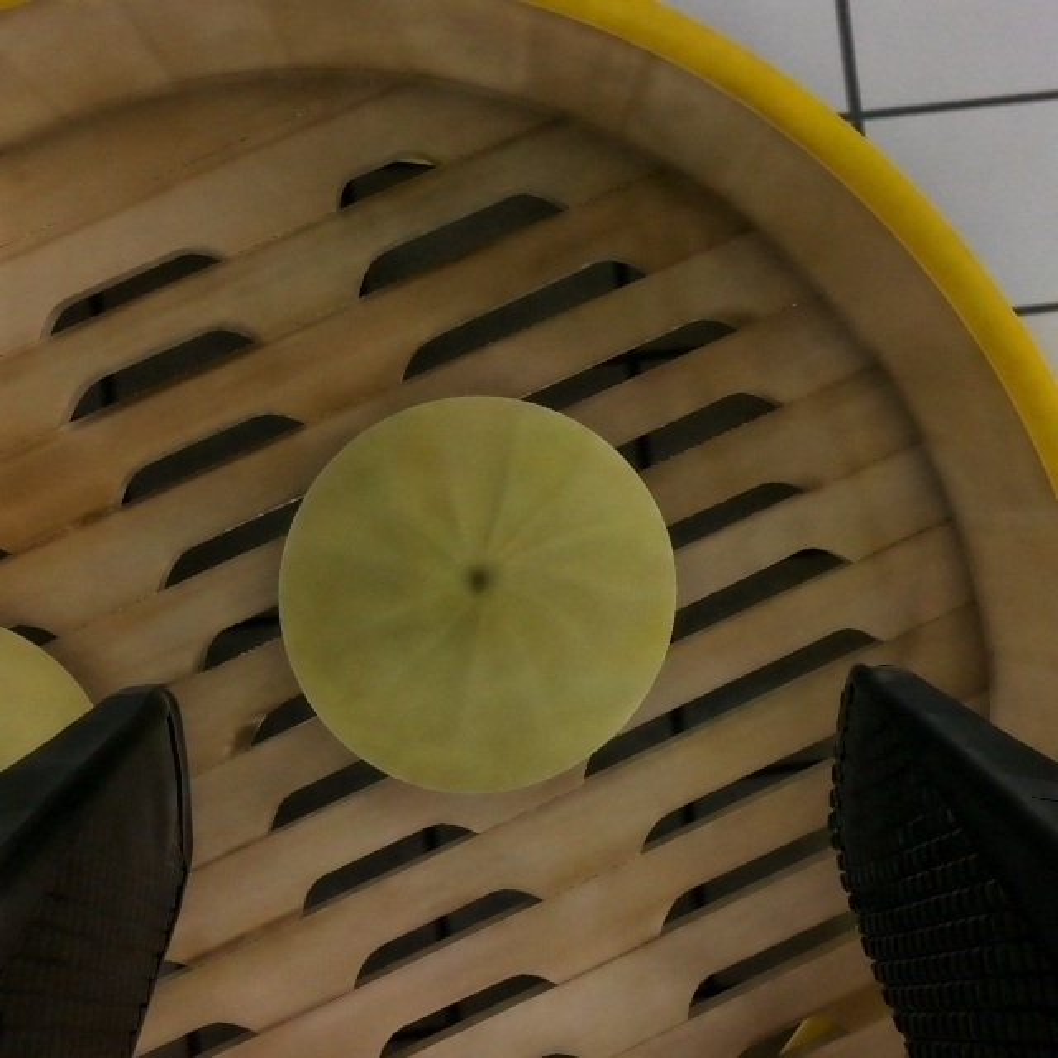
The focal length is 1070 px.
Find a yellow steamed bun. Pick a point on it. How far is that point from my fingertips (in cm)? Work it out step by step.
Where the fingertips would meet: at (512, 745), depth: about 11.8 cm
Yellow steamed bun: at (478, 632), depth: about 12.9 cm
Ahead = object depth - fingertip depth = 12.9 - 11.8 = 1.1 cm
Right of the fingertips: about -0.4 cm
Down from the fingertips: about -1.1 cm
Straight-line distance = sqrt(ahead^2 + right^2 + down^2) = sqrt(1.1^2 + (-0.4)^2 + (-1.1)^2) = 1.6 cm
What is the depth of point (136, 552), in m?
0.166
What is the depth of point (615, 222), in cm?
16.9
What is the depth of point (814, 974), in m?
0.173
